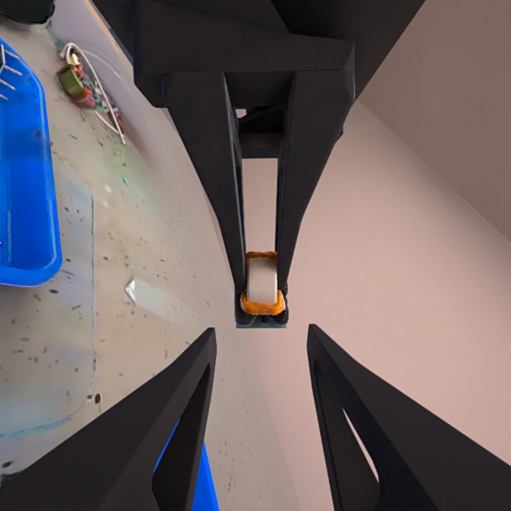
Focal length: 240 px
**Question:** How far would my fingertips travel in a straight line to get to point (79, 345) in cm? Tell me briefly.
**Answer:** Point (79, 345) is located 19.0 centimeters from the end effector's fingertips.

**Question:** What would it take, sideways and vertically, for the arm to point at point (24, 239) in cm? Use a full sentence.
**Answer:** Pointing the fingers straight at point (24, 239) calls for a shift of 18.1 centimeters to the left and 1.1 centimeters up.

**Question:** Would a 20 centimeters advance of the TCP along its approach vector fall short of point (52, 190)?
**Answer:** No

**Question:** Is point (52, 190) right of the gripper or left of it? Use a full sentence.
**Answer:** In the photo, point (52, 190) is found to the left of the gripper.

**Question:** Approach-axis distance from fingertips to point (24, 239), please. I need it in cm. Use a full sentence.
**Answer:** The remaining forward travel before the fingers are even with point (24, 239) is 8.7 centimeters.

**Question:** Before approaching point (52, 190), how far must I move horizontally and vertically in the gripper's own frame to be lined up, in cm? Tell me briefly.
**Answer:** Go 18.0 centimeters to the left and 4.0 centimeters up.

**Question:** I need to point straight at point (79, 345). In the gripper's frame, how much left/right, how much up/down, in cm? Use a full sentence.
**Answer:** Move the gripper 15.7 centimeters to the left and 8.2 centimeters down.

